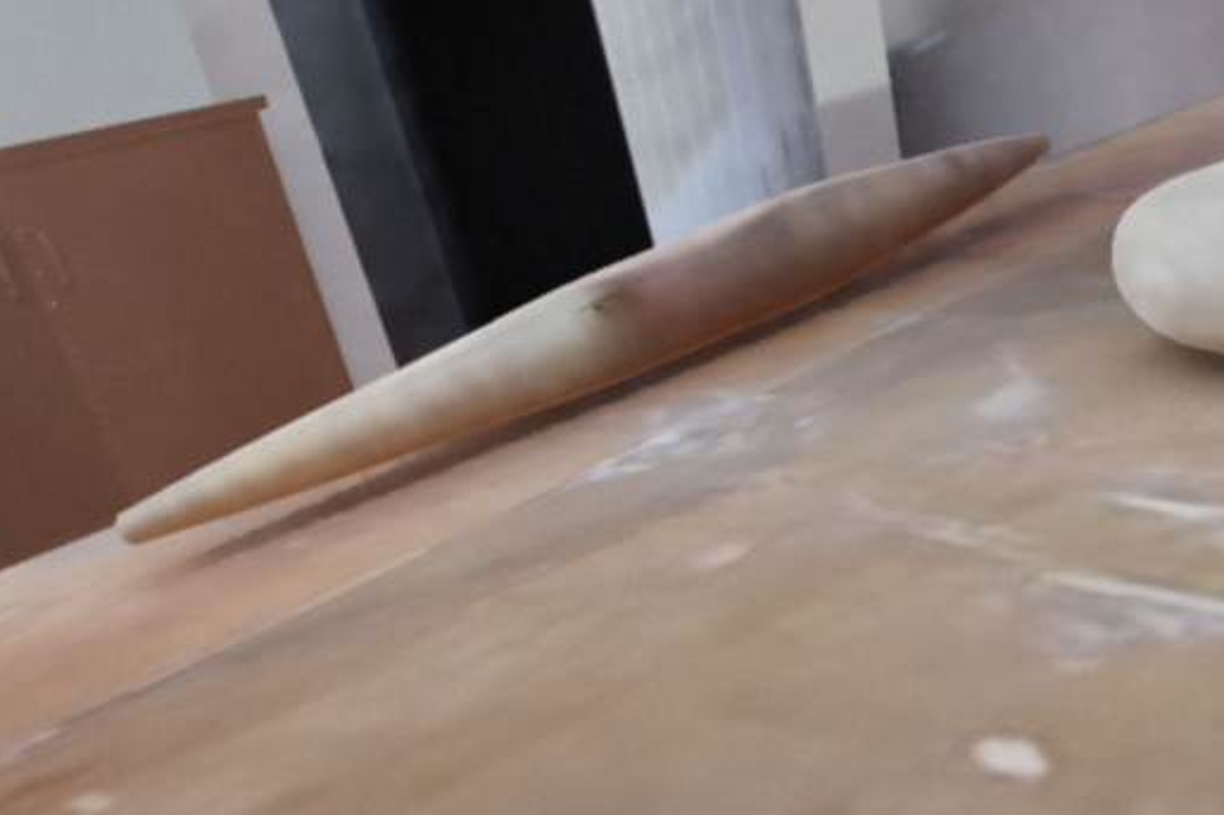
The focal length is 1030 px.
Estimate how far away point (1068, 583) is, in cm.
13.5
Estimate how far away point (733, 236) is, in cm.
28.7
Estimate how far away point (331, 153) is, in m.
0.69
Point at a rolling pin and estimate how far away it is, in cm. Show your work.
Pixel: (790, 269)
Edge pixels: (562, 287), (605, 387)
Size in the image = √((605 − 562)² + (387 − 287)²) = 109 px
Physical size ≈ 2.8 cm
Depth = focal length × physical size ÷ size in the image = 1030 × 2.8 ÷ 109 = 26.5 cm
